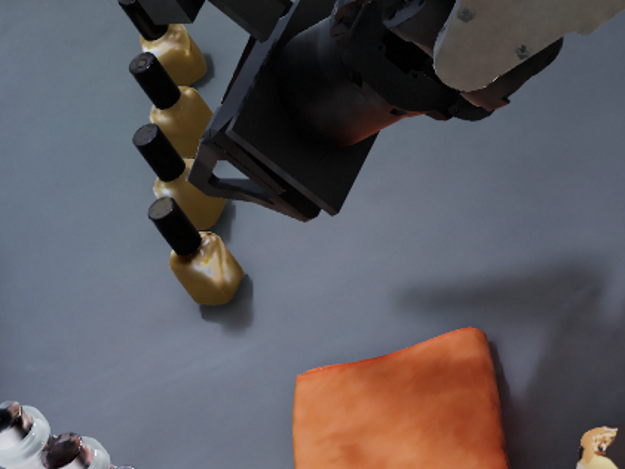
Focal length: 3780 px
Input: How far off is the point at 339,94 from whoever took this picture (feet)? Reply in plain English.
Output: Relative to the camera, the point at 339,94 sits at a depth of 5.6 ft.
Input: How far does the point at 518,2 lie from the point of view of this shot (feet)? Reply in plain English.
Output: From the viewpoint of this photo, the point at 518,2 is 5.2 ft away.
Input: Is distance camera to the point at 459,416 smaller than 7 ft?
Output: Yes
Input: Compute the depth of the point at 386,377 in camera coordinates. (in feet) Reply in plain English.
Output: As far as I can tell, the point at 386,377 is 5.9 ft from the camera.
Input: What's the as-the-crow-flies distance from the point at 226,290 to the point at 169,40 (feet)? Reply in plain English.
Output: The vector from the point at 226,290 to the point at 169,40 has a length of 0.6 ft.
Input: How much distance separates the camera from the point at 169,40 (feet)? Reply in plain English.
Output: From where the picture was taken, the point at 169,40 is about 6.7 ft away.
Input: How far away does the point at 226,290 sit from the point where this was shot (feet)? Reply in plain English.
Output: The camera sees the point at 226,290 at a depth of 6.3 ft.
